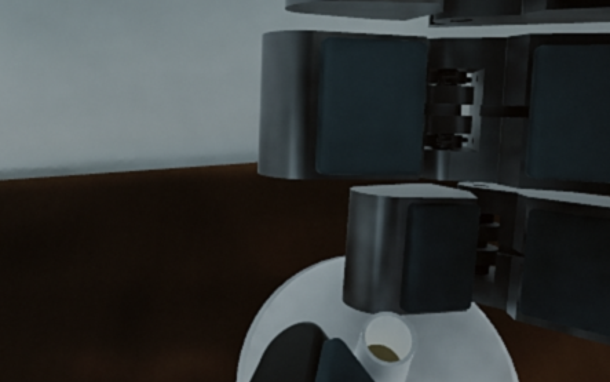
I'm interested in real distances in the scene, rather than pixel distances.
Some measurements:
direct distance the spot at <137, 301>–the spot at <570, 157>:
19 centimeters
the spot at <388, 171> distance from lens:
9 centimeters
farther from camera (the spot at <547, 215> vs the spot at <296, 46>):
the spot at <547, 215>
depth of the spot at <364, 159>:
9 centimeters
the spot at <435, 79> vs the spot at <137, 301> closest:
the spot at <435, 79>
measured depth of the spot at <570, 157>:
9 centimeters
